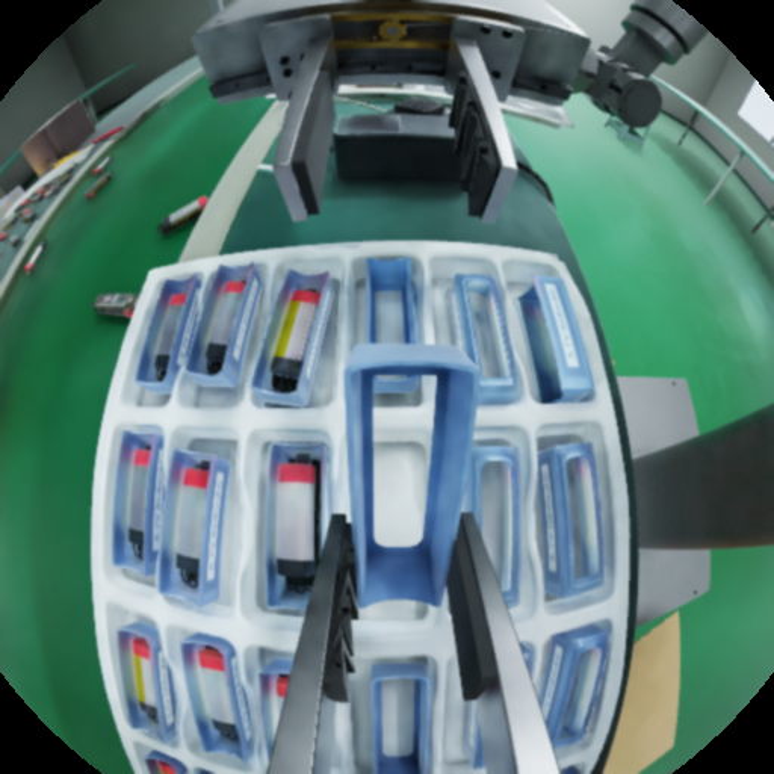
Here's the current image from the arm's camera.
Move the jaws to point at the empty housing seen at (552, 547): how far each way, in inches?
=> 3.1 inches to the right / 2.1 inches down
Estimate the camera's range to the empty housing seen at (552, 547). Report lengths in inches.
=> About 5.5 inches
